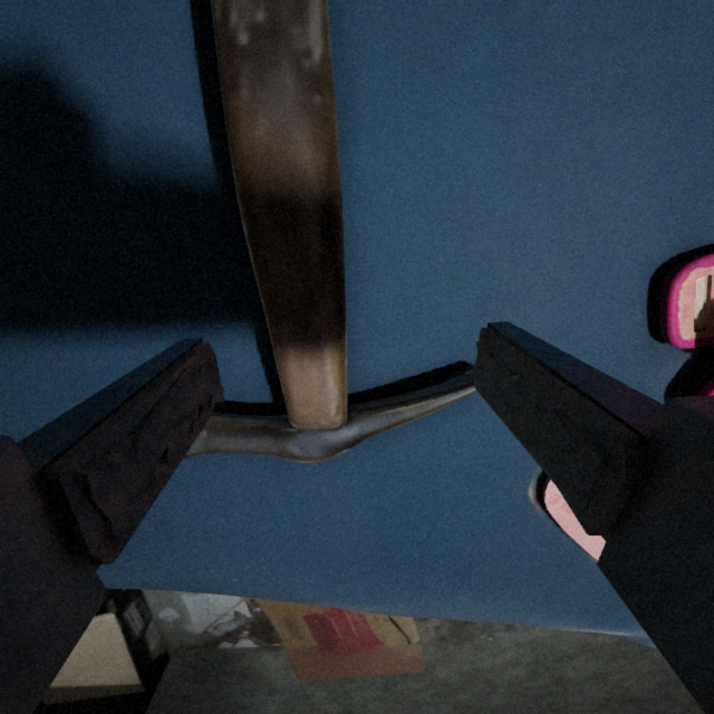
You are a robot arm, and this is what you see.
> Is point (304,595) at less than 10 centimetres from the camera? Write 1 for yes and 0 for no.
0
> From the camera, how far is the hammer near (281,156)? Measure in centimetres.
9.2 centimetres.
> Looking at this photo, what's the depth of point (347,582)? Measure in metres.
0.203 metres.
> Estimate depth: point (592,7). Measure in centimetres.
10.0 centimetres.
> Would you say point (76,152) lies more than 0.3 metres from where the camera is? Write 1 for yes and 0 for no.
0
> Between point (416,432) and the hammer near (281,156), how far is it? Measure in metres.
0.131 metres.
